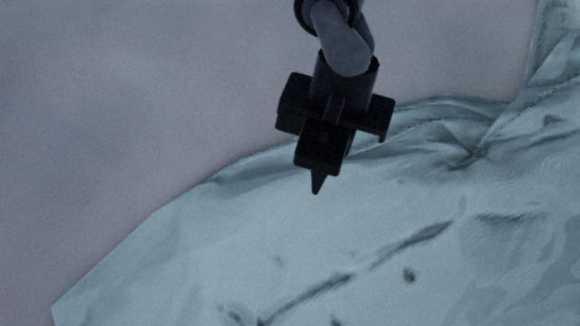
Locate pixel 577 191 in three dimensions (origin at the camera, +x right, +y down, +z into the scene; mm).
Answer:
(287, 28, 1498)

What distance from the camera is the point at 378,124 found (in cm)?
135.9

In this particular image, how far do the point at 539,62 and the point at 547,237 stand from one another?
0.799 feet

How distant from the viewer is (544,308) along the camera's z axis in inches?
58.50

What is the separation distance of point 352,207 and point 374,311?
10.9 cm

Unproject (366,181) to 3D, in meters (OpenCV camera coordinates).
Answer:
(0.078, 0.019, 1.524)

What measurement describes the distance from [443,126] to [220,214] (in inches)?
9.74

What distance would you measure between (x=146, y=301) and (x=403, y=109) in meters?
0.34

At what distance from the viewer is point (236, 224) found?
5.037 feet

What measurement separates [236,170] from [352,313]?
0.669 ft

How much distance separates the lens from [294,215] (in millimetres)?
1525

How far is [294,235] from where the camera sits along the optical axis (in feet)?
4.99

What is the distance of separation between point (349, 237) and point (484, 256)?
13.7 cm

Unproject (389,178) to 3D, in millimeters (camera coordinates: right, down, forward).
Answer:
(101, 16, 1521)

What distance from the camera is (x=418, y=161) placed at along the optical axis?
1.51 m

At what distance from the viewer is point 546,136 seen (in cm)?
150.6

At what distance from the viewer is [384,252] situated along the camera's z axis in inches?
59.24

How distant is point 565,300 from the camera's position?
1486mm
